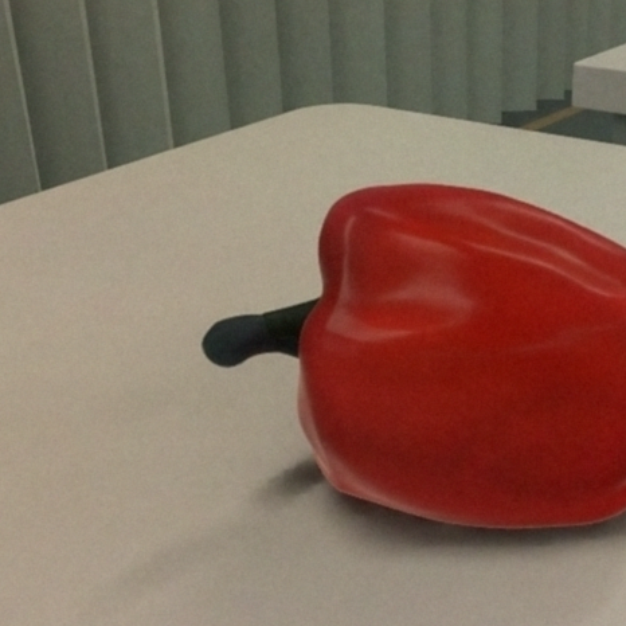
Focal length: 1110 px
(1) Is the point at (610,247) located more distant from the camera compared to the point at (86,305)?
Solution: No
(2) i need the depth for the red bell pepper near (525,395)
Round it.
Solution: Around 21 cm
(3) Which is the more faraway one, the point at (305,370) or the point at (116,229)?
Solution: The point at (116,229)
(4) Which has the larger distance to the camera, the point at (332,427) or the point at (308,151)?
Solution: The point at (308,151)
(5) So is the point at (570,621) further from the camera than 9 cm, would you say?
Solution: Yes
